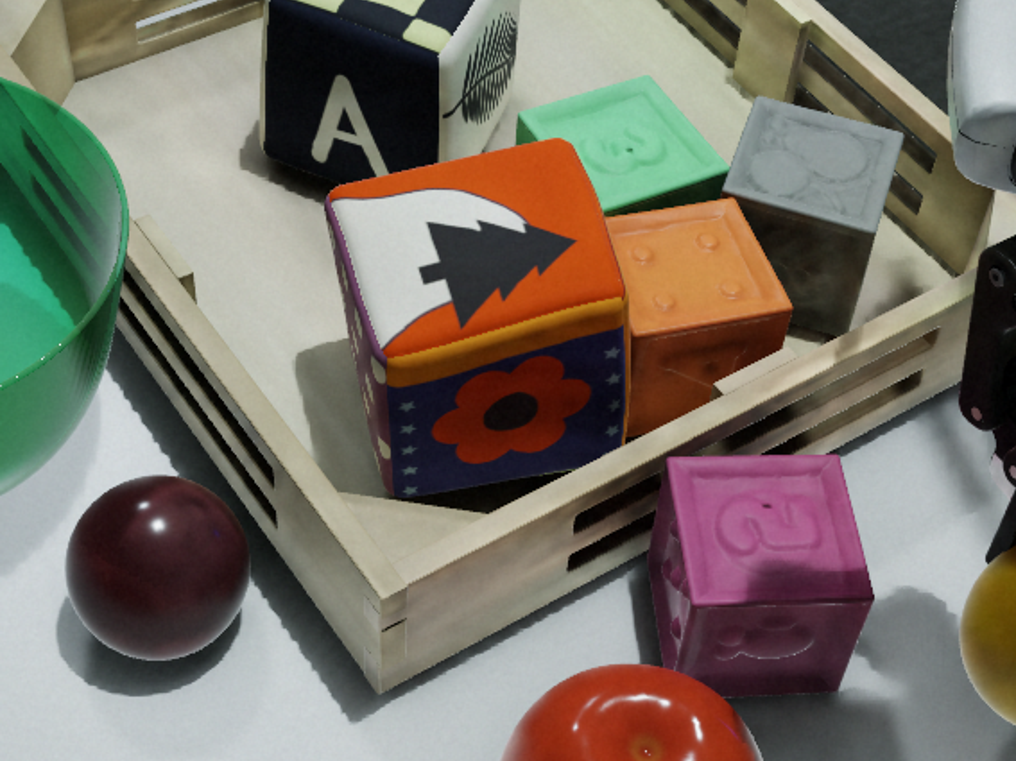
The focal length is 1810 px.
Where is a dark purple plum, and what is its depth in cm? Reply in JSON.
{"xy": [176, 589], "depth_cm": 51.8}
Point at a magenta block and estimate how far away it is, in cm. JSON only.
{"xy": [789, 523], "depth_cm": 53.5}
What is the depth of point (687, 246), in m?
0.598
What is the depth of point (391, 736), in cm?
53.8
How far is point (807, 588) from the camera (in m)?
0.522
